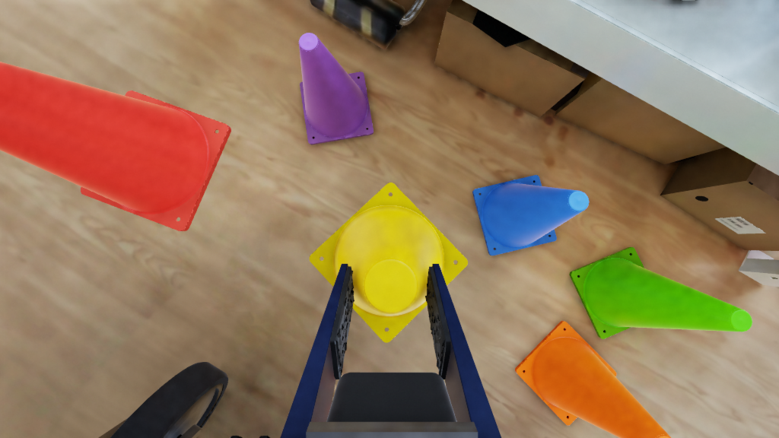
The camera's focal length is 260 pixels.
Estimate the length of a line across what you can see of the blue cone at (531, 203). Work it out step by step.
Real span: about 12.8 cm
Edges: (526, 177), (541, 244)
Span in the image = sqrt((541 - 526)^2 + (244 - 177)^2) = 69 px
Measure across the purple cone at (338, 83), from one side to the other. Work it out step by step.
Real span: about 12.8 cm
Edges: (300, 90), (365, 79)
Span in the image = sqrt((365 - 300)^2 + (90 - 79)^2) = 66 px
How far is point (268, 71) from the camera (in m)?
0.524
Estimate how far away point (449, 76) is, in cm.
51.8
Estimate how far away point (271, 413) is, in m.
0.469
